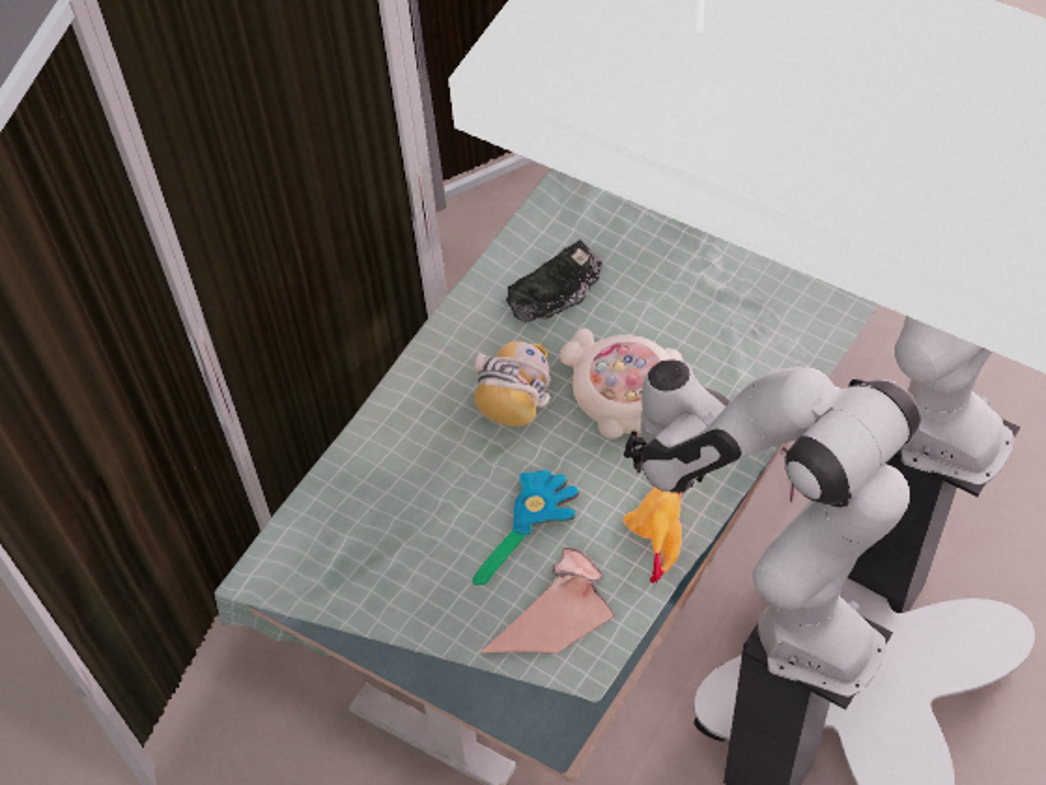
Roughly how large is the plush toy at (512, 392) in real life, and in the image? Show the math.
Physical span ≈ 16.2 cm
Endpoints: (512, 342), (512, 426)
Apparent span = 426 - 342 = 84 px
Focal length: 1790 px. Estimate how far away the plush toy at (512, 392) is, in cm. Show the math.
Depth = focal length · physical span / apparent span = 1790 · 16.2 / 84 = 345.2 cm
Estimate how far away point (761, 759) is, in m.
3.584
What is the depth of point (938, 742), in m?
3.676
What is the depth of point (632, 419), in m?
3.401
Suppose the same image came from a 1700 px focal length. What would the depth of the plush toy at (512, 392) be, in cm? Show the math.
Depth = focal length · physical span / apparent span = 1700 · 16.2 / 84 = 327.9 cm
